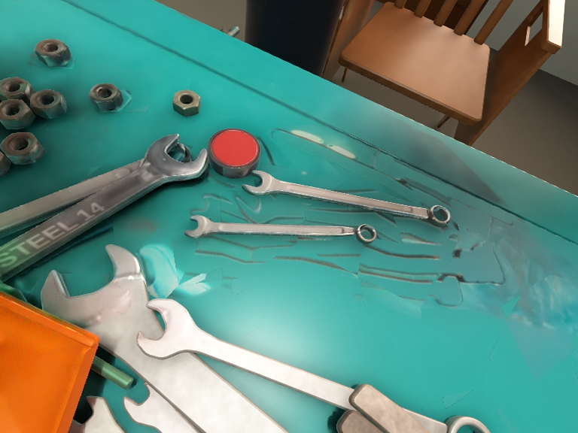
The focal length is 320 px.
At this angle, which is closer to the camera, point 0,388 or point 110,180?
point 0,388

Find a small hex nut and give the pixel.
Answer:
(182, 111)

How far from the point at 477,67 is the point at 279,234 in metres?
1.219

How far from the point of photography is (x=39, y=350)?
11.4 centimetres

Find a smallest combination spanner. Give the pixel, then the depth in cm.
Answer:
[224,228], 18.1 cm

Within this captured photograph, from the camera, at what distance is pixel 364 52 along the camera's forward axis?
101.3cm

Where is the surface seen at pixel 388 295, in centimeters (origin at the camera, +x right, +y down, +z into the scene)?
(5.7, 4.6, 18.3)

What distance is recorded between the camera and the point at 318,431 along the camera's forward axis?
0.477ft

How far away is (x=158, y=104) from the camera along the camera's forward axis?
0.222 meters

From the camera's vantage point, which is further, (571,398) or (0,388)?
(571,398)

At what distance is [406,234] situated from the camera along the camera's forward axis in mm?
204

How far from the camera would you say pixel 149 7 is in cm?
27.0

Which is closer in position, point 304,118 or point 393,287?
point 393,287

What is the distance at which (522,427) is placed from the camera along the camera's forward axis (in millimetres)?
161

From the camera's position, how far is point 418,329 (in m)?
0.176

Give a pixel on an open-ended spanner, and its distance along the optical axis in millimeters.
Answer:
[174, 319], 147 millimeters

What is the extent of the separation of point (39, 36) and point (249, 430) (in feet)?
0.968

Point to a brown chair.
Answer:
(466, 90)

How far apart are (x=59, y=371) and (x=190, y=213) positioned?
9.6cm

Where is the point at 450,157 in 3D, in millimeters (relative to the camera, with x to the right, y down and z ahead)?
(124, -45, 245)

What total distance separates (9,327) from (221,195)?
11.3cm
